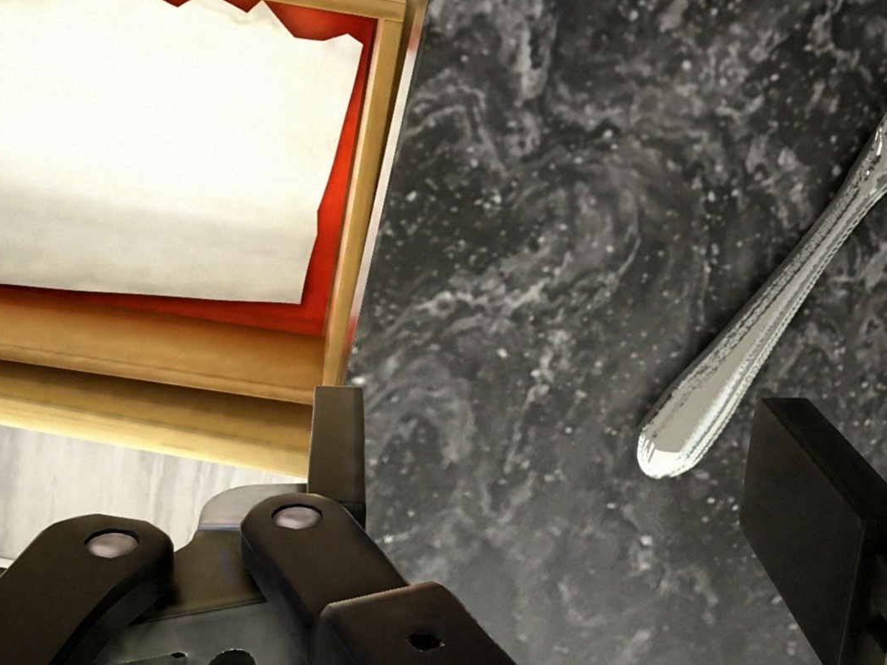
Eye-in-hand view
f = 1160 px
offset from gripper axis to the point at (563, 165) (centimetres)	right 2.8, then up 0.9
the point at (64, 149) from gripper fingertips (centimetres)	33.3
distance from fingertips to the silver knife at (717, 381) (centimetres)	18.0
the point at (563, 165) along-axis distance ahead of gripper (centimetres)	16.2
approach-axis distance from fingertips to the point at (839, 360) (centimetres)	16.6
